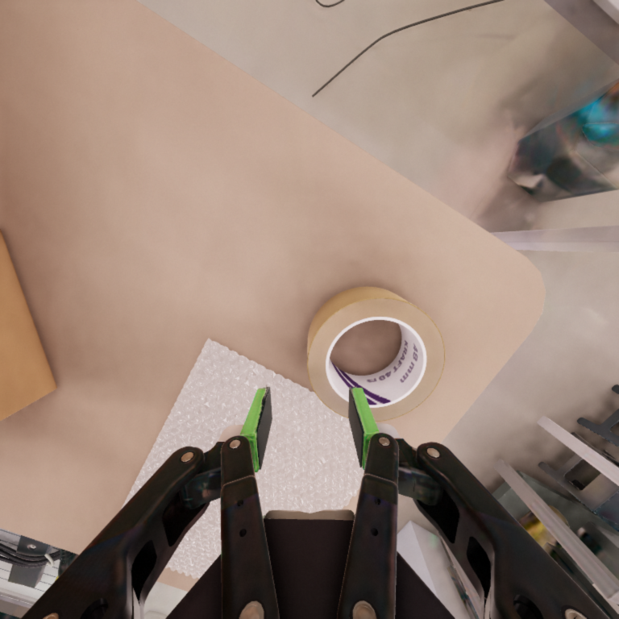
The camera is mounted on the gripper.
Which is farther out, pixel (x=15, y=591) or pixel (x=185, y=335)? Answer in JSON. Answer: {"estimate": "pixel (x=15, y=591)"}
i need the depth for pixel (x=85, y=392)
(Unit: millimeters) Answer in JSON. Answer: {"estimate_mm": 259}
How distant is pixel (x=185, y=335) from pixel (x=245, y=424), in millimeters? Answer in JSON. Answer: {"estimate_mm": 155}
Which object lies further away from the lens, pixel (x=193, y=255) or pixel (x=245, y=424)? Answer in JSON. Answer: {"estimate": "pixel (x=193, y=255)"}
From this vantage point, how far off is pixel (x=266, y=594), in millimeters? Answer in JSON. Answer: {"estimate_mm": 58}
